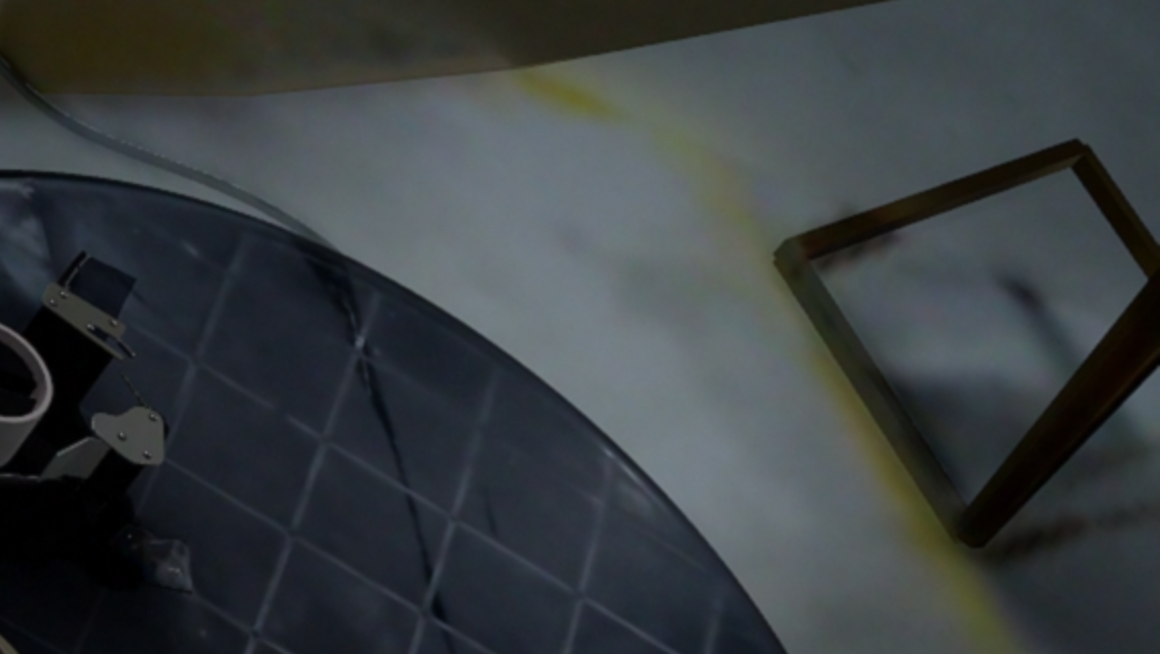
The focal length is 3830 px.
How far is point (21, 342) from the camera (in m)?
2.355
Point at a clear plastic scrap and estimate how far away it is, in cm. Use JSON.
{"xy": [156, 558], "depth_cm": 236.6}
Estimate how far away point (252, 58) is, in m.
3.993
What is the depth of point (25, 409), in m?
2.327
